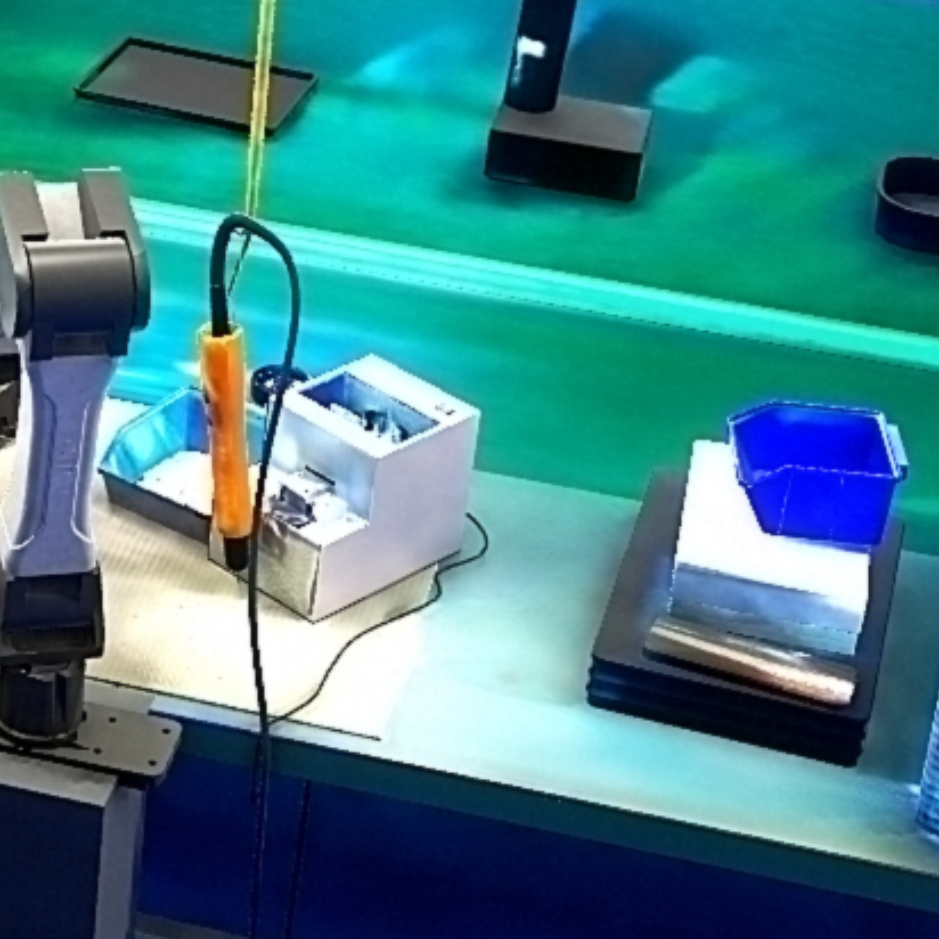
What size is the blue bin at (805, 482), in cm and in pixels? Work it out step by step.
Real span: about 12.3 cm
Opposite edges: (734, 463), (899, 480)
Span in the image = sqrt((899 - 734)^2 + (480 - 463)^2) = 166 px
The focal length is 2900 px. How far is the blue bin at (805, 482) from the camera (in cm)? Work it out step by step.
Depth = focal length * real span / span in the image = 2900 * 12.3 / 166 = 214.9 cm
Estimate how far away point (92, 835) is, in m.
2.035
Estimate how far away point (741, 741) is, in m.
2.134
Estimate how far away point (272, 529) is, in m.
2.238
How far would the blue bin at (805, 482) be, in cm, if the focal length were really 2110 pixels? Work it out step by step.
Depth = focal length * real span / span in the image = 2110 * 12.3 / 166 = 156.3 cm
